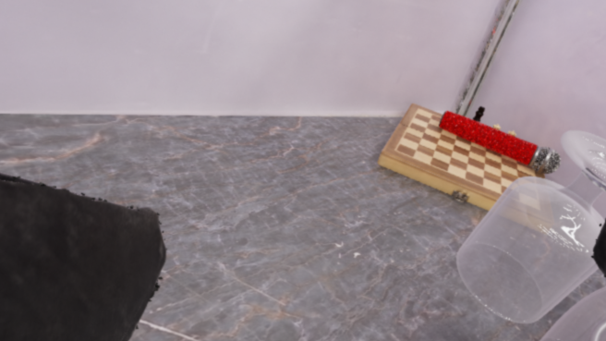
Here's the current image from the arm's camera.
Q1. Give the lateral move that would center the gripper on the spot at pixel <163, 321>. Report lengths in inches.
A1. Left: 6.2 inches.

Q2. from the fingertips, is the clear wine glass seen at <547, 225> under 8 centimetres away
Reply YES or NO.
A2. NO.

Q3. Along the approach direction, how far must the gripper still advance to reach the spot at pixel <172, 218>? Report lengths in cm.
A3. 32.4 centimetres.

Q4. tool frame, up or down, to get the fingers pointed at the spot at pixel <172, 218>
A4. Down.

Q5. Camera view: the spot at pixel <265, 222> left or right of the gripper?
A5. Left.

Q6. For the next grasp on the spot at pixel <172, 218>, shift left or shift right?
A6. Left.

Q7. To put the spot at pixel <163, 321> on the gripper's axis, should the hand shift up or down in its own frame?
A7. Down.

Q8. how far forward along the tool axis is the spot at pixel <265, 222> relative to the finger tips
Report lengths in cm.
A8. 35.1 centimetres.

